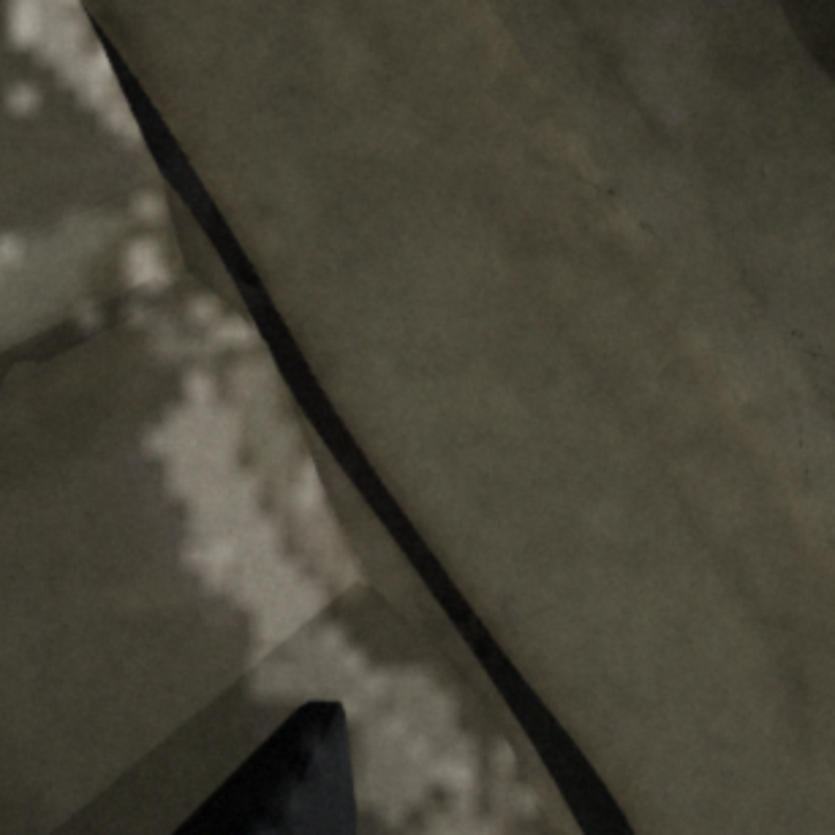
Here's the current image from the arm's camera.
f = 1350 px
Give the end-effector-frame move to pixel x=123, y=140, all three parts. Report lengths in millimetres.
74 to the left, then 13 up, then 102 forward
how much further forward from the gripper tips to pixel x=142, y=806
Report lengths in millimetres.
42
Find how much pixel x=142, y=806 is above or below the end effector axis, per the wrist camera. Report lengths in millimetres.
51 down
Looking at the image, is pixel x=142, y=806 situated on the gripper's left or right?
left
